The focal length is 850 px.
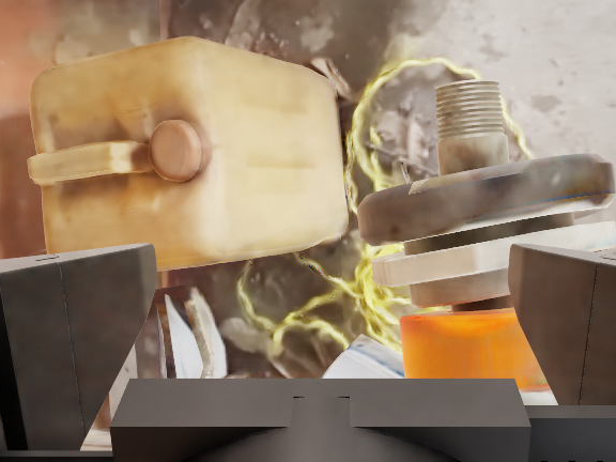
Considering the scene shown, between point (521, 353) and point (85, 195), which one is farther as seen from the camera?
point (85, 195)

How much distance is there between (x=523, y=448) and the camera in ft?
0.316

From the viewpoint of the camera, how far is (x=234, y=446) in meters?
0.096

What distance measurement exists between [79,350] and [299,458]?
81 mm

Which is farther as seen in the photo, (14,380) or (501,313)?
(501,313)

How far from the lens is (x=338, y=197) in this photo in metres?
1.099

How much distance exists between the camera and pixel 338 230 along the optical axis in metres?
1.108

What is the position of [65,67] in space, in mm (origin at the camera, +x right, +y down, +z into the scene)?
(-258, -174, 912)

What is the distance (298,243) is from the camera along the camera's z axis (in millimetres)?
1015

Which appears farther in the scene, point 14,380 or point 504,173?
point 504,173

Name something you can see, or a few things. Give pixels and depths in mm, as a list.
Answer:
- yellow jerrycan [96, 135]: 912 mm
- long metal pipe [473, 106]: 234 mm
- grey ring [480, 215]: 218 mm

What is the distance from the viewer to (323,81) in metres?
1.101

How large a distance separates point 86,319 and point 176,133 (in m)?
0.681

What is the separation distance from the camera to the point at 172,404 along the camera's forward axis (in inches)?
3.97

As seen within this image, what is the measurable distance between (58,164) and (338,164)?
37.4cm

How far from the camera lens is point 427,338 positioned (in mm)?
230

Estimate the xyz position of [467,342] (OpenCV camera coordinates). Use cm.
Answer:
(4.2, 3.0, 22.2)

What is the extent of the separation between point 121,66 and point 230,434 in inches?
32.55
